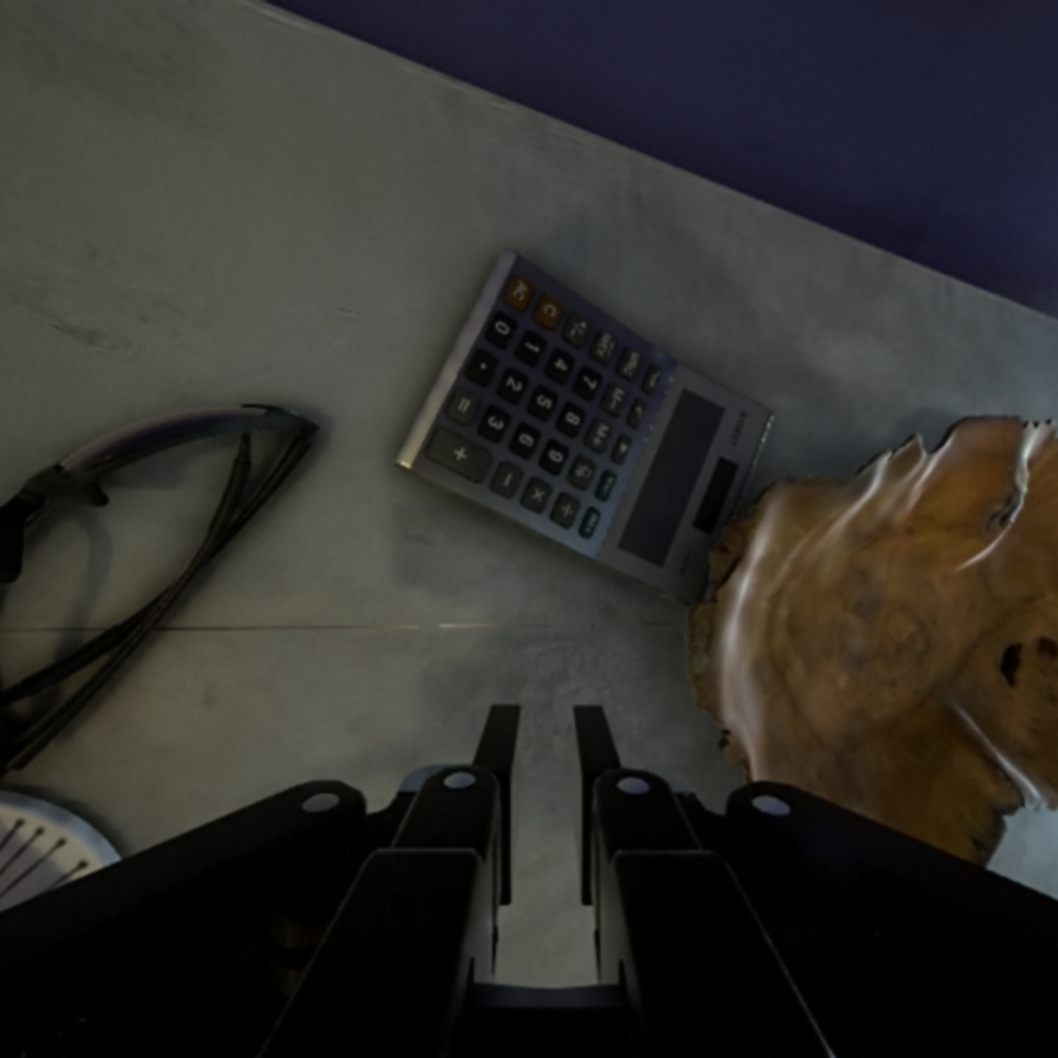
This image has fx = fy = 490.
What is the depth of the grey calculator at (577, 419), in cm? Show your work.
Physical size ≈ 13.9 cm
Opposite edges: (450, 356), (741, 502)
Size in the image = sqrt((741 - 450)^2 + (502 - 356)^2) = 326 px
Depth = focal length * physical size / size in the image = 490 * 13.9 / 326 = 20.9 cm
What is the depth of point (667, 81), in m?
0.219
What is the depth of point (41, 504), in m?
0.142
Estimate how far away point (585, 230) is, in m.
0.221
